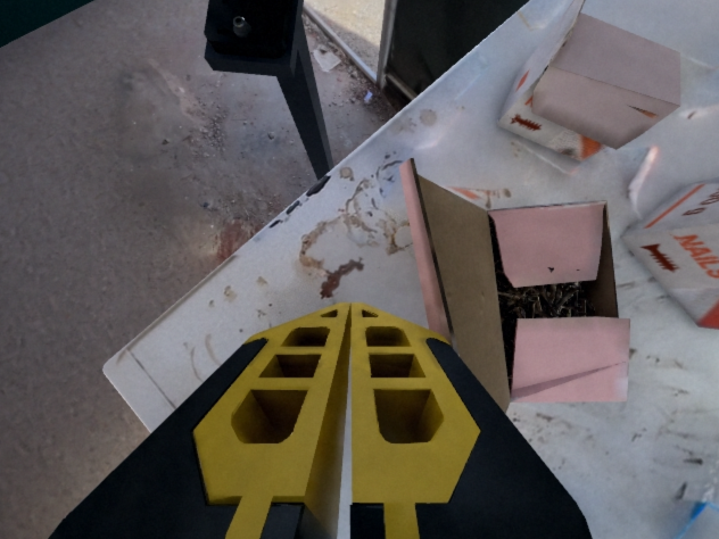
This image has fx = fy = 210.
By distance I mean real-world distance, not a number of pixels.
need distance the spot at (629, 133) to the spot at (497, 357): about 204 millimetres
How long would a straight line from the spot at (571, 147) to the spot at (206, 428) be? about 305 millimetres
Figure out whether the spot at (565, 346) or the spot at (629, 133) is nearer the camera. the spot at (565, 346)
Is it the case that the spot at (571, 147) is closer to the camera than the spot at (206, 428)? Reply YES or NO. NO
